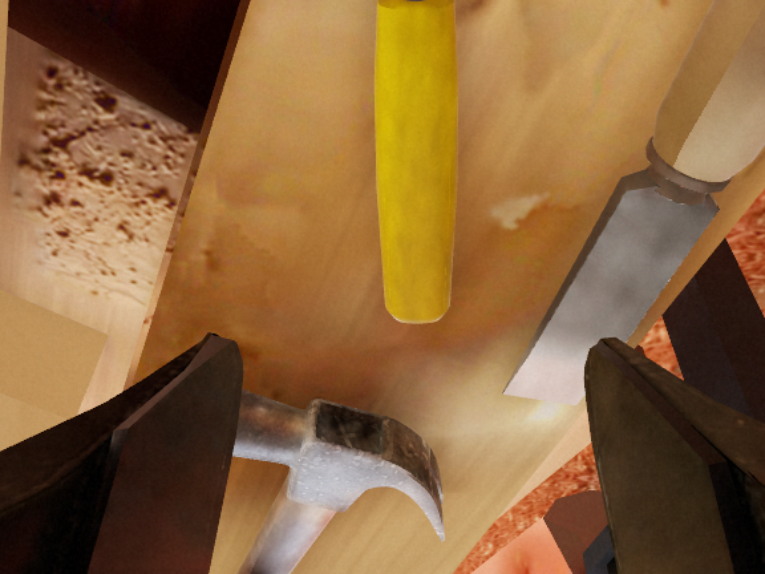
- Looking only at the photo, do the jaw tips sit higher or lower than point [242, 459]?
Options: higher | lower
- higher
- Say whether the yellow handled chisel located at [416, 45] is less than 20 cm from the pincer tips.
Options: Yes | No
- Yes
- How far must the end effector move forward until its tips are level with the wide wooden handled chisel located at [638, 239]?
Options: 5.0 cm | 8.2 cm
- 8.2 cm
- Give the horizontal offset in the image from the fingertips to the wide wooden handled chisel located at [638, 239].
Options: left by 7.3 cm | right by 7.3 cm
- right by 7.3 cm
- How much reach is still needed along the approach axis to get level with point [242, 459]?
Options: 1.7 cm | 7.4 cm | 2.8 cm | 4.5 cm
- 7.4 cm
